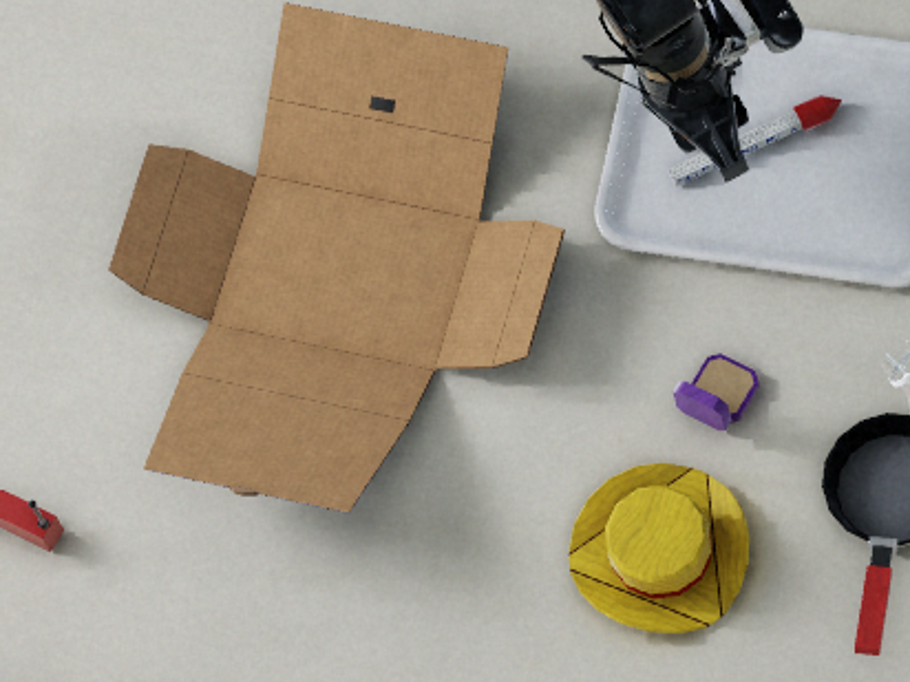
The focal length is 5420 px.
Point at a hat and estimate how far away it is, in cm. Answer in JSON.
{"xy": [692, 528], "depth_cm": 390.0}
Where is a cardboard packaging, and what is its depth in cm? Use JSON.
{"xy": [327, 230], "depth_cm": 404.8}
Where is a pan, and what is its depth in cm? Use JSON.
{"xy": [895, 471], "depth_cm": 394.7}
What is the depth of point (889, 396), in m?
3.97
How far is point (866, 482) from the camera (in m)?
3.95
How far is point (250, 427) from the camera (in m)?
3.94
